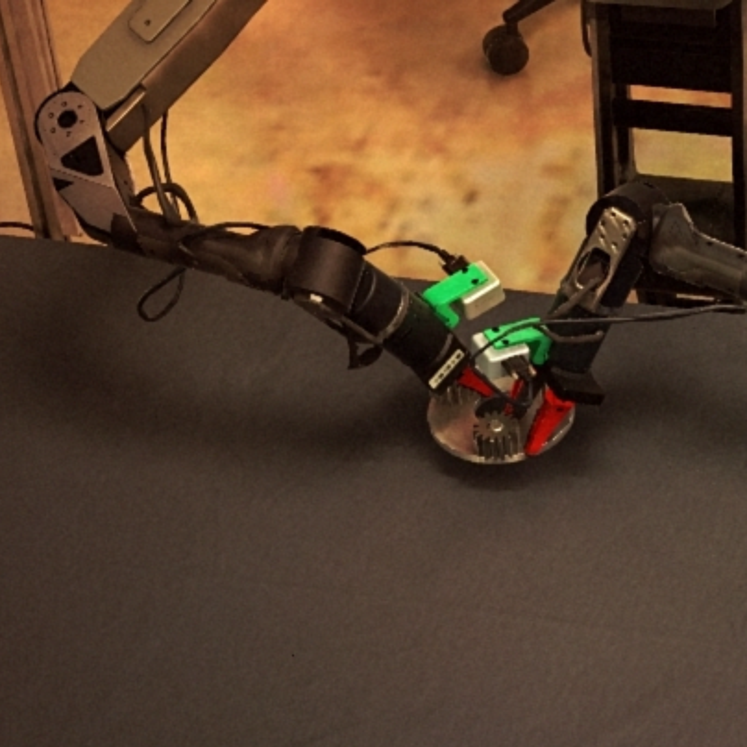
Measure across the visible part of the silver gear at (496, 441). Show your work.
Actual span ≈ 4.4 cm
Opposite edges: (493, 411), (499, 458)
Apparent span = sqrt((499 - 493)^2 + (458 - 411)^2) = 47 px
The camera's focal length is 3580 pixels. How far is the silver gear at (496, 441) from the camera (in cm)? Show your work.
Distance from the camera = focal length * actual span / apparent span = 3580 * 4.4 / 47 = 335.1 cm
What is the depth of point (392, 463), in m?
3.36
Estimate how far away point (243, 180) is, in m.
5.19
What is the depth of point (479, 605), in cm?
320.6
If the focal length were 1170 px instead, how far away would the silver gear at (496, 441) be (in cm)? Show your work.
Distance from the camera = focal length * actual span / apparent span = 1170 * 4.4 / 47 = 109.5 cm
